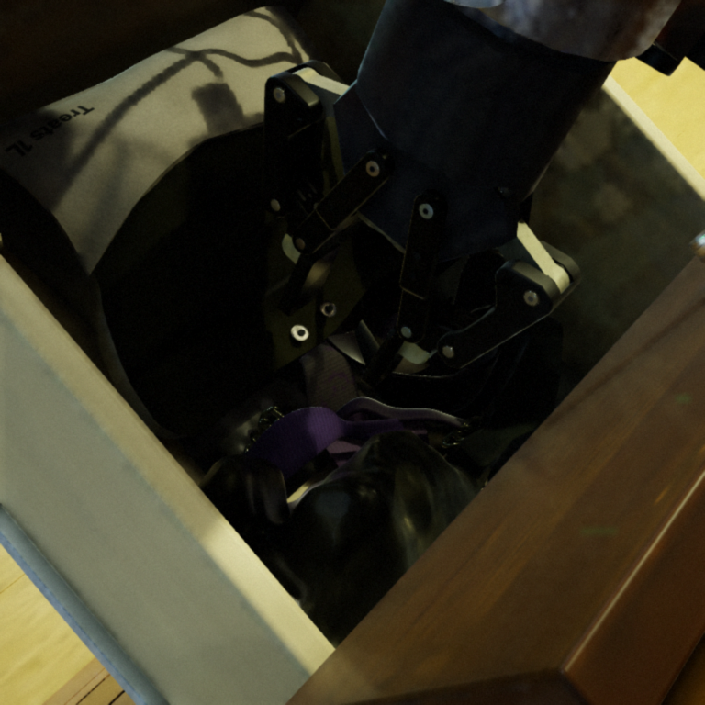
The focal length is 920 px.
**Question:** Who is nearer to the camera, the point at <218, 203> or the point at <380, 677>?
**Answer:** the point at <380, 677>

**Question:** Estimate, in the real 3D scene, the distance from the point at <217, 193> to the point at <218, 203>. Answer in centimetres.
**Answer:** 0.4 cm

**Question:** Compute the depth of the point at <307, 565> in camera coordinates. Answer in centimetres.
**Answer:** 36.1 cm

